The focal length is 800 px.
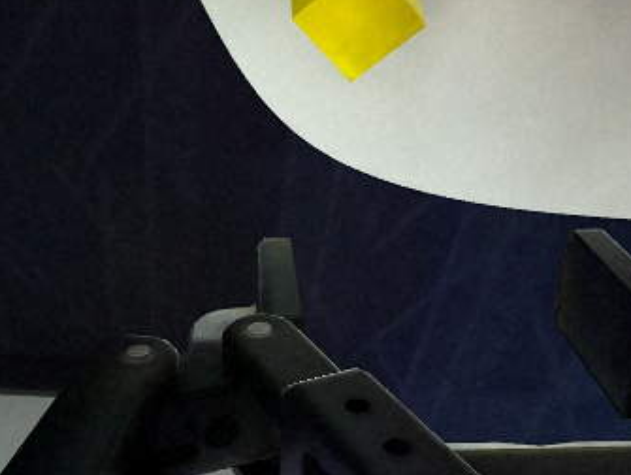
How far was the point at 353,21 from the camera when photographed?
243 millimetres

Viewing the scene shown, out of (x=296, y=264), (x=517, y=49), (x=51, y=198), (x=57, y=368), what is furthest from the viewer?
(x=57, y=368)

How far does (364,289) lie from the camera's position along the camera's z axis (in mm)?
1498

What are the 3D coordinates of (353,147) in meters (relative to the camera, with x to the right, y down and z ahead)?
(0.015, -0.038, 0.350)

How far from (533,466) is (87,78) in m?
1.16

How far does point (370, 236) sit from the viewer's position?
1.41m

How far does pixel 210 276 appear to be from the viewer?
1.46 meters

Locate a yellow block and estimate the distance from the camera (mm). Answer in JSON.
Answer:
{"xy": [343, 14], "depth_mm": 241}

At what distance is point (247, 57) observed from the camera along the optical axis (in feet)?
1.04

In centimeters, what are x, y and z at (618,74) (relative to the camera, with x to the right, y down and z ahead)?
(11.6, -6.2, 33.3)

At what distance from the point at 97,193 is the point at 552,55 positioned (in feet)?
3.56

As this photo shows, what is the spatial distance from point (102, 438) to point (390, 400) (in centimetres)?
3.6

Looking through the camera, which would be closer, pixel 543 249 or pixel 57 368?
pixel 543 249

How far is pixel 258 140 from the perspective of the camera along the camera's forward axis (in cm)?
125.9

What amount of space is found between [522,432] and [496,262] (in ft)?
1.82

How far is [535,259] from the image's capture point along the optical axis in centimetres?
146.4

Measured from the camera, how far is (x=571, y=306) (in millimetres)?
168

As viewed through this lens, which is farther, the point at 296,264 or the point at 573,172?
the point at 296,264
